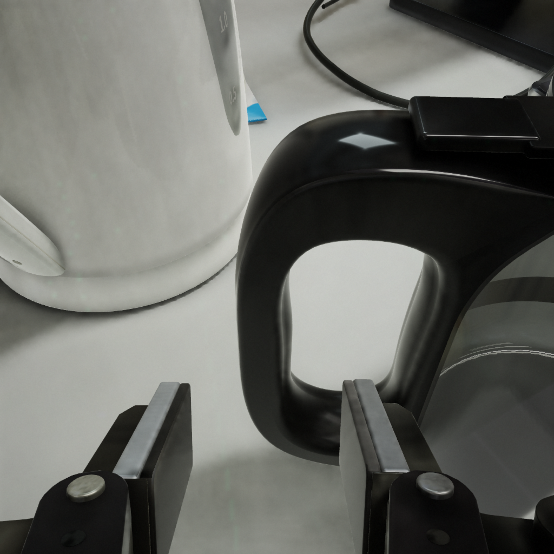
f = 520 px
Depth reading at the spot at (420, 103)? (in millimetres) 107
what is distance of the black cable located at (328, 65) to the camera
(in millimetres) 461
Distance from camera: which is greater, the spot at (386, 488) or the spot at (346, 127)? spot at (346, 127)
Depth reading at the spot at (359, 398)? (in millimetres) 108
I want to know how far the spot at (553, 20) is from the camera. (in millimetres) 518
